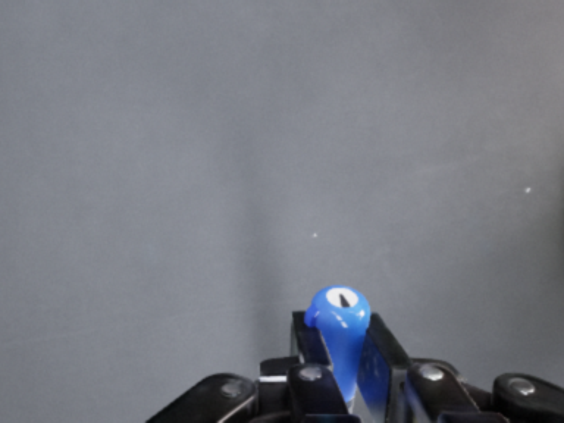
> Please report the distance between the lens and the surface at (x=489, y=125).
About 297 mm.
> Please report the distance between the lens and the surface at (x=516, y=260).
About 306 mm.
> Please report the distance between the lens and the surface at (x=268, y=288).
About 295 mm.
